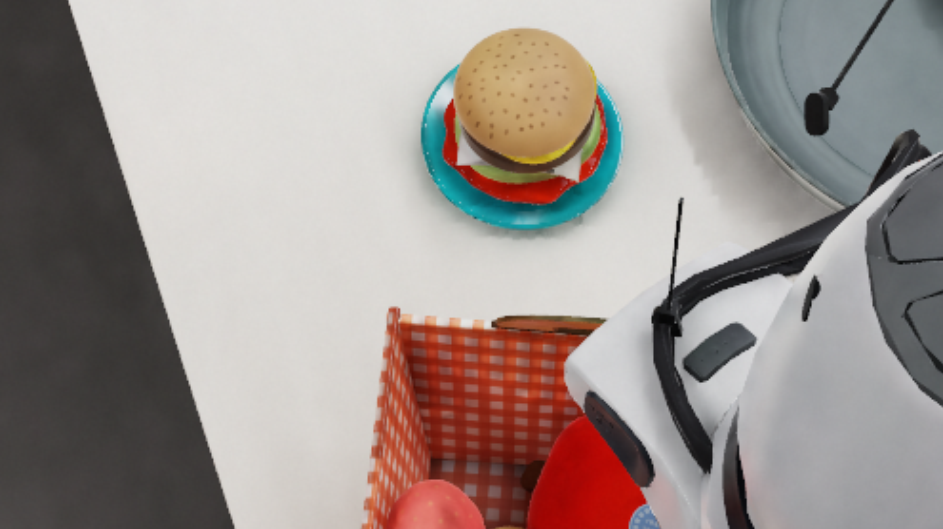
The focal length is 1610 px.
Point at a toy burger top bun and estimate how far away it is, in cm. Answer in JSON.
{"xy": [547, 78], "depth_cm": 73.1}
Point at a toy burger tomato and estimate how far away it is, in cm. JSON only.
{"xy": [555, 185], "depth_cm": 76.3}
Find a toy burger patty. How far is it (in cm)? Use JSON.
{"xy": [515, 166], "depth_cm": 74.7}
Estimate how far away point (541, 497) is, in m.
0.663
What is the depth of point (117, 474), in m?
1.522
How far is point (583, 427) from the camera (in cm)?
67.0
